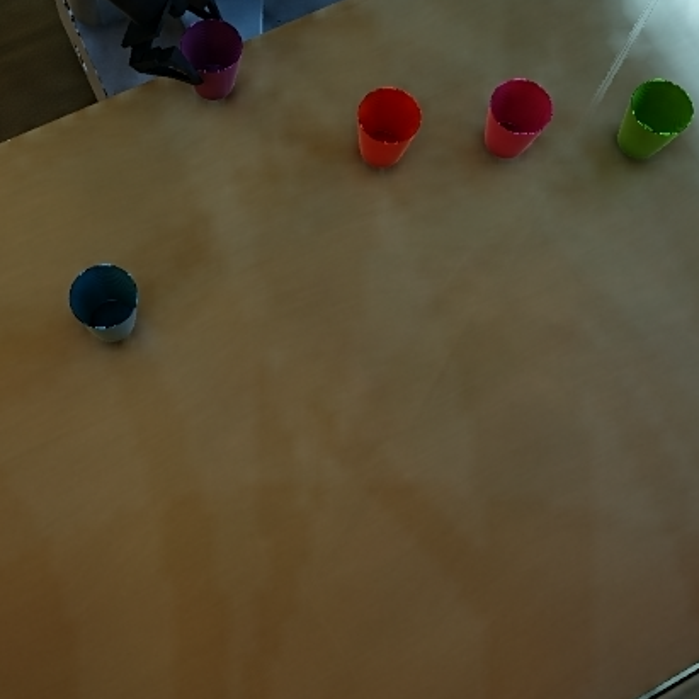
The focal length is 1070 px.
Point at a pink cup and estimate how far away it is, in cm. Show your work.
Position in the image: (519, 125)
Edges: (486, 142), (542, 86)
Span in pixels = √((542 − 486)² + (142 − 86)²) = 79 px
Real span ≈ 9.6 cm
Depth = focal length × real span ÷ span in pixels = 1070 × 9.6 ÷ 79 = 130.0 cm
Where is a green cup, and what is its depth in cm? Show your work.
Position in the image: (650, 125)
Edges: (620, 148), (681, 88)
Span in pixels = √((681 − 620)² + (148 − 88)²) = 86 px
Real span ≈ 10.2 cm
Depth = focal length × real span ÷ span in pixels = 1070 × 10.2 ÷ 86 = 126.9 cm
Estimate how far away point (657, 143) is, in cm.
132.0
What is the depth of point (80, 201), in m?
1.329
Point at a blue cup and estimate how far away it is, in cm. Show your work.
Position in the image: (92, 289)
Edges: (103, 265), (103, 339)
Span in pixels = 339 − 265 = 74 px
Real span ≈ 8.5 cm
Depth = focal length × real span ÷ span in pixels = 1070 × 8.5 ÷ 74 = 122.9 cm
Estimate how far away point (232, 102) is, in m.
1.383
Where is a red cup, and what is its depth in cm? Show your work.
Position in the image: (393, 126)
Edges: (389, 88), (389, 166)
Span in pixels = 166 − 88 = 78 px
Real span ≈ 9.6 cm
Depth = focal length × real span ÷ span in pixels = 1070 × 9.6 ÷ 78 = 131.7 cm
